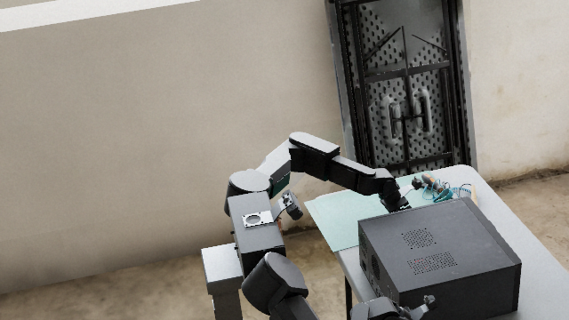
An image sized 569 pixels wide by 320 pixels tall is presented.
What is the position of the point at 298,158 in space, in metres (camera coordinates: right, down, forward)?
(0.044, -0.004, 2.542)

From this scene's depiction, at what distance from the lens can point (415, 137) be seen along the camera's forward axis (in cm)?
354.2

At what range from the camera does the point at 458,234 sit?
2.266 m

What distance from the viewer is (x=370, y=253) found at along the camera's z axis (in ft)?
7.538

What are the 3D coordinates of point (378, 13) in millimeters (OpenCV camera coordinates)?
(396, -618, 3353)

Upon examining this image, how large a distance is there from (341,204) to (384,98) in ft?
2.863

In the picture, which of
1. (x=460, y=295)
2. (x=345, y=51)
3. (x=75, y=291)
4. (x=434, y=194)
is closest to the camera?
(x=460, y=295)

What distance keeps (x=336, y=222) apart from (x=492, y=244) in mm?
597

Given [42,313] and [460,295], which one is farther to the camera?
[42,313]

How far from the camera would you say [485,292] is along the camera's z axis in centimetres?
215.7

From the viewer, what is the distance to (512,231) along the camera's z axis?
8.305ft

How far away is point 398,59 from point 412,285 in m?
1.546

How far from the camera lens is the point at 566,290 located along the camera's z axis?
89.77 inches

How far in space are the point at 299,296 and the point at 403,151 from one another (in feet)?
5.807

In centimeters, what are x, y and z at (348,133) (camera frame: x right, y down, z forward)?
(27.5, -11.4, 343.8)

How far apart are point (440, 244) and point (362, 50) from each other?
1.352 m

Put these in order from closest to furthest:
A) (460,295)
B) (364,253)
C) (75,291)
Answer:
1. (460,295)
2. (364,253)
3. (75,291)

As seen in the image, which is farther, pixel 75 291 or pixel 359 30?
pixel 75 291

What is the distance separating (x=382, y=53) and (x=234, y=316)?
163.2 centimetres

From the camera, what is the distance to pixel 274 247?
1985mm

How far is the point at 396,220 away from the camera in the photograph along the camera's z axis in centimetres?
234.6

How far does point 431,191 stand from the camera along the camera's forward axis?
2755 mm

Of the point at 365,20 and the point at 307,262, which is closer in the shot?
the point at 365,20
